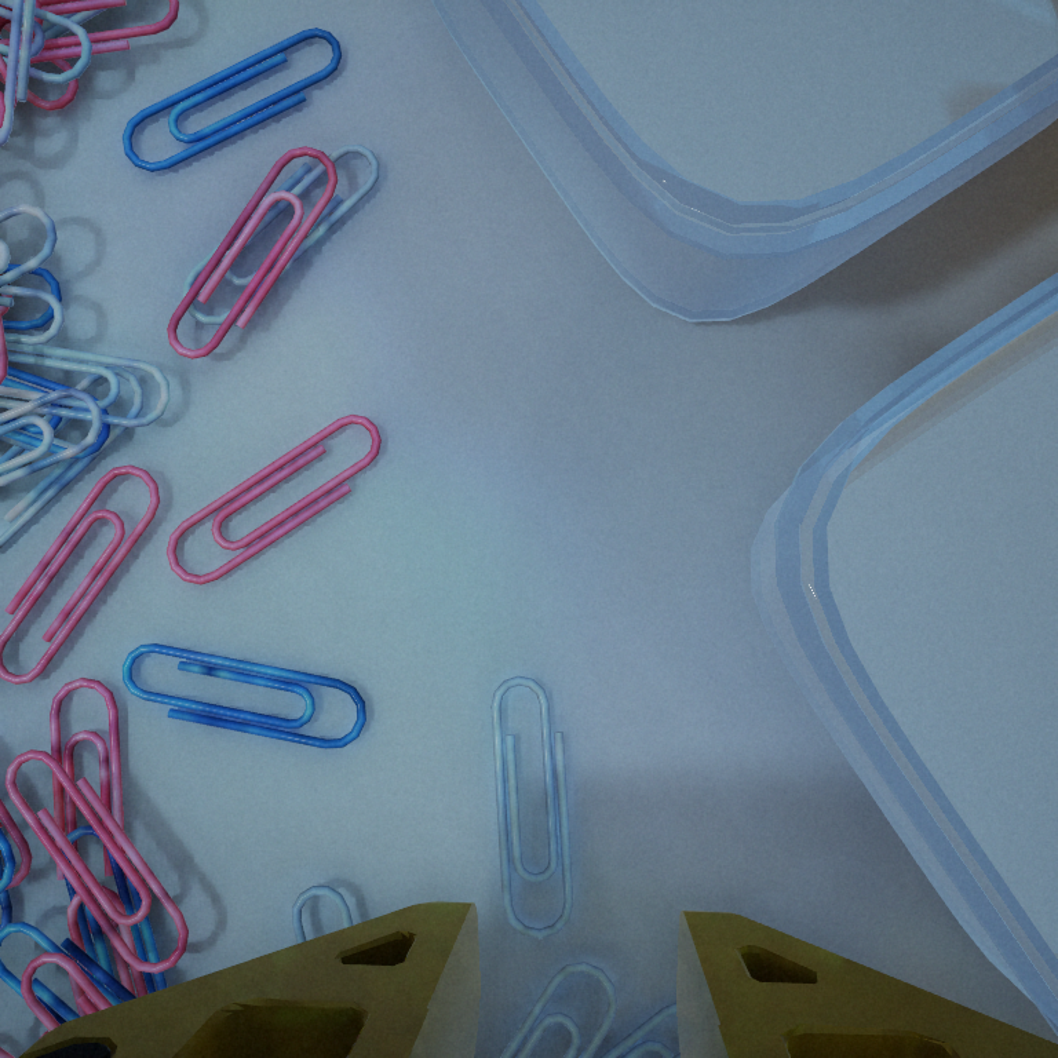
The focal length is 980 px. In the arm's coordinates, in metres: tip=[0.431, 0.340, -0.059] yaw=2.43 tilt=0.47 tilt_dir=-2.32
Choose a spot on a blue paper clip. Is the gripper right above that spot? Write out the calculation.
Blue paper clip: at (307, 33)
Going straight down, the gripper lands at: (572, 871)
Error right in the image ≈ -0.035 m
Error up in the image ≈ 0.106 m
Image right, in the arm's axes = (cos(yaw), sin(yaw)) = (cos(2.43), sin(2.43)) = (-0.757, 0.653)
Image up, in the arm's axes = (-sin(yaw), cos(yaw)) = (-0.653, -0.757)
Move = error right × image right + error up × image up = -0.035 × (-0.757, 0.653) + 0.106 × (-0.653, -0.757) = (-0.043, -0.103) m
Target = tip + move = (0.431, 0.340) + (-0.043, -0.103) = (0.388, 0.237) m
Length of the move = √((-0.043)² + (-0.103)²) = 0.112 m
Lined up (within 0.02 m)? 0.112 ≥ 0.02, so no
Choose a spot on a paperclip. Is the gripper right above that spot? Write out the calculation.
Paperclip: at (548, 810)
Going straight down, the gripper lands at: (572, 871)
Error right in the image ≈ -0.003 m
Error up in the image ≈ 0.008 m
Image right, in the arm's axes = (cos(yaw), sin(yaw)) = (cos(2.43), sin(2.43)) = (-0.757, 0.653)
Image up, in the arm's axes = (-sin(yaw), cos(yaw)) = (-0.653, -0.757)
Move = error right × image right + error up × image up = -0.003 × (-0.757, 0.653) + 0.008 × (-0.653, -0.757) = (-0.003, -0.008) m
Target = tip + move = (0.431, 0.340) + (-0.003, -0.008) = (0.428, 0.332) m
Length of the move = √((-0.003)² + (-0.008)²) = 0.009 m
Lined up (within 0.02 m)? 0.009 < 0.02, so yes
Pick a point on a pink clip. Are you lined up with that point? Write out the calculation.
Pink clip: at (323, 433)
Going straight down, the gripper lands at: (572, 871)
Error right in the image ≈ -0.032 m
Error up in the image ≈ 0.053 m
Image right, in the arm's axes = (cos(yaw), sin(yaw)) = (cos(2.43), sin(2.43)) = (-0.757, 0.653)
Image up, in the arm's axes = (-sin(yaw), cos(yaw)) = (-0.653, -0.757)
Move = error right × image right + error up × image up = -0.032 × (-0.757, 0.653) + 0.053 × (-0.653, -0.757) = (-0.010, -0.061) m
Target = tip + move = (0.431, 0.340) + (-0.010, -0.061) = (0.421, 0.279) m
Length of the move = √((-0.010)² + (-0.061)²) = 0.062 m
Lined up (within 0.02 m)? 0.062 ≥ 0.02, so no
